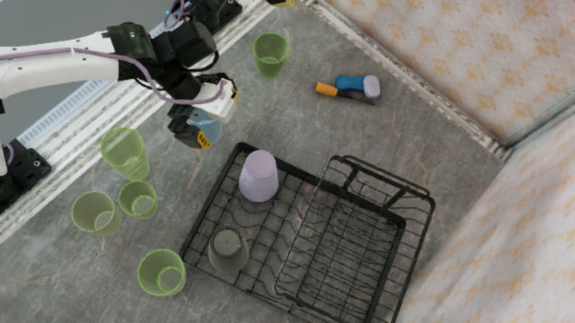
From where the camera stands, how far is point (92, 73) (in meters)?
0.743

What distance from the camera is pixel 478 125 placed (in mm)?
1263

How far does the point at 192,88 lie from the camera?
0.872 m

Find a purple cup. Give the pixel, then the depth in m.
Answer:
[259,170], 0.953 m

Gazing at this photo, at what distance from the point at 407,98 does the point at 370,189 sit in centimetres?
26.5

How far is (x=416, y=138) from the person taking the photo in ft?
3.865

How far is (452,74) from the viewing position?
1210mm

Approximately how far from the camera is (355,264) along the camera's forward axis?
1.061 metres

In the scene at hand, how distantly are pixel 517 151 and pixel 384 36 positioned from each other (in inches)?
17.56

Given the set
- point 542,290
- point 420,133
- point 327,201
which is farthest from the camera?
point 420,133

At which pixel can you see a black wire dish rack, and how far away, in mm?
[296,171], 1066 mm

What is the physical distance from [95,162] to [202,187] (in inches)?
9.68

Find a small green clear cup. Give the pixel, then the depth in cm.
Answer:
(144, 200), 106.0 cm

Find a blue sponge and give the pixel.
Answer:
[350,84]

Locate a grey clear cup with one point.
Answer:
(222, 246)

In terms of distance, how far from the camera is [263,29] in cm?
124.5

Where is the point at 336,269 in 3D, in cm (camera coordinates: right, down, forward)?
(10.6, 23.5, 105.3)

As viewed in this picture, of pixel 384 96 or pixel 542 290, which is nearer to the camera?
pixel 542 290

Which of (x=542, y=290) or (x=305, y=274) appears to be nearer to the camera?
(x=542, y=290)

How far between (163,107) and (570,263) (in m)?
0.896

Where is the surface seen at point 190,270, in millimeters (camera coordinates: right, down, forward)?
(-204, 231, 1025)

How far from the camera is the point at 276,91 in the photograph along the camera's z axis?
118.8 centimetres
